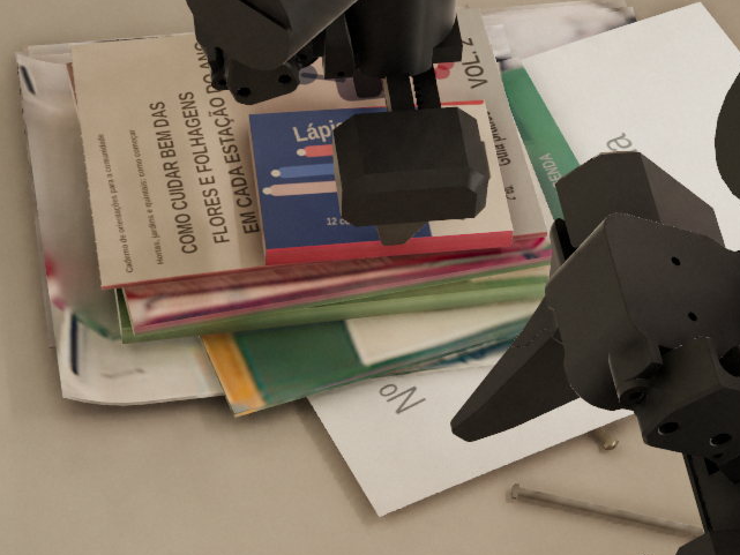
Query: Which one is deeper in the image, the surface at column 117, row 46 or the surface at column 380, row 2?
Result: The surface at column 117, row 46.
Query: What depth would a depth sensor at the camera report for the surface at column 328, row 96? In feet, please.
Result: 4.1 feet.
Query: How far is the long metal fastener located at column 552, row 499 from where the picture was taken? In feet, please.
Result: 3.8 feet.
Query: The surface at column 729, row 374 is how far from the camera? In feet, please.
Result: 2.3 feet.
